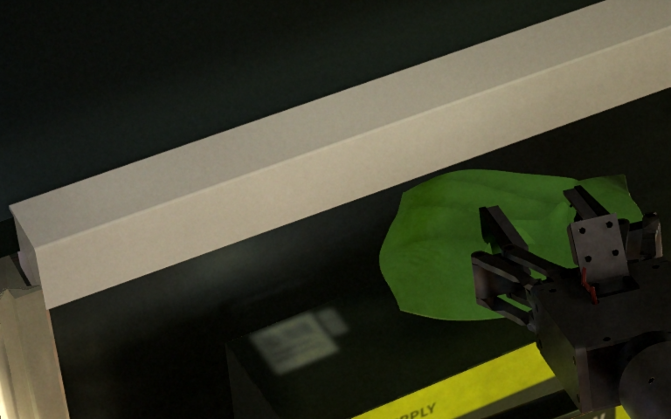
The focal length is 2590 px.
the point at (x=578, y=361) depth: 1.38m.
distance from camera to the point at (x=635, y=325): 1.40m.
real distance the point at (x=501, y=206) to the point at (x=635, y=325): 0.22m.
estimated depth of the point at (x=574, y=278): 1.45m.
the point at (x=501, y=206) camera range: 1.59m.
measured distance the point at (x=463, y=230) to the point at (x=574, y=278): 0.14m.
